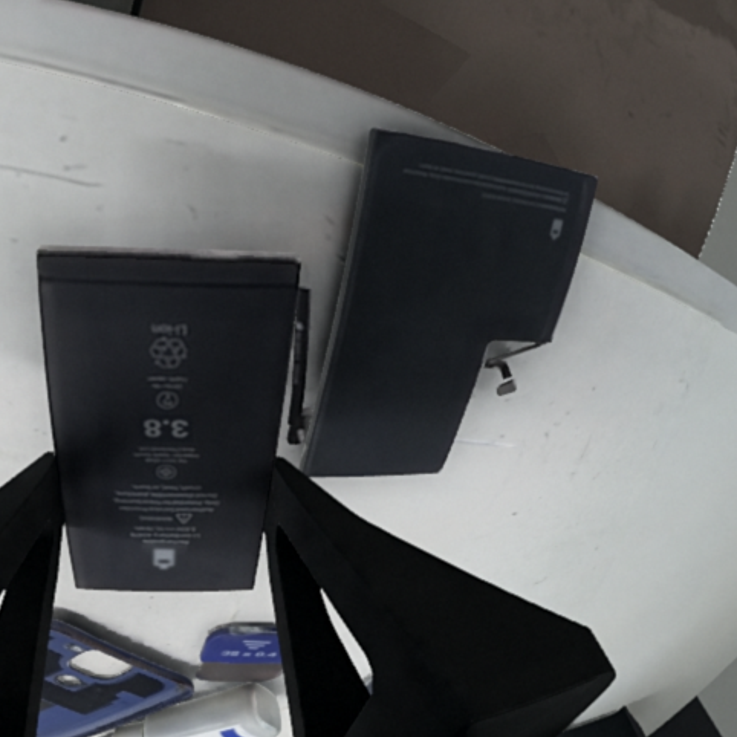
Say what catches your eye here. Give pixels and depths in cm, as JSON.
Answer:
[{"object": "black rectangular battery", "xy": [161, 383], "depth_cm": 9.0}, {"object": "small blue block", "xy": [243, 647], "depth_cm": 18.6}, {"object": "blue phone back cover", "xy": [92, 702], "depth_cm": 19.4}]

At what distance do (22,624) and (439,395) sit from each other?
0.110 meters

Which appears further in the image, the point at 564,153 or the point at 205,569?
the point at 564,153

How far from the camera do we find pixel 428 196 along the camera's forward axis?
0.384 feet

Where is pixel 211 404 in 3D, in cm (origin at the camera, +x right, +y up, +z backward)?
(-2.7, -0.7, -9.5)

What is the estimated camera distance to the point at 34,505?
7.5 cm

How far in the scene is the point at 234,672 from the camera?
0.199 m

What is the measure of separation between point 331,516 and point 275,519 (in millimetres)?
24

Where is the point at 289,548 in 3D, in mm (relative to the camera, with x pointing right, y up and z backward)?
(-14, -35, -103)

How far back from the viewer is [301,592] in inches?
3.87

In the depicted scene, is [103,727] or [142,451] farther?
[103,727]

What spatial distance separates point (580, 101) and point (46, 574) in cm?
113.6

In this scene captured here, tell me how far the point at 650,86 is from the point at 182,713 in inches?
50.65

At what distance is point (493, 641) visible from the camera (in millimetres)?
52

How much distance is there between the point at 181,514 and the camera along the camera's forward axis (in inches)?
4.17

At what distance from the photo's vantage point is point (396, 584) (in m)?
0.063

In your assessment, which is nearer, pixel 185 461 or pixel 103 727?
pixel 185 461

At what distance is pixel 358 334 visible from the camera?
0.420ft
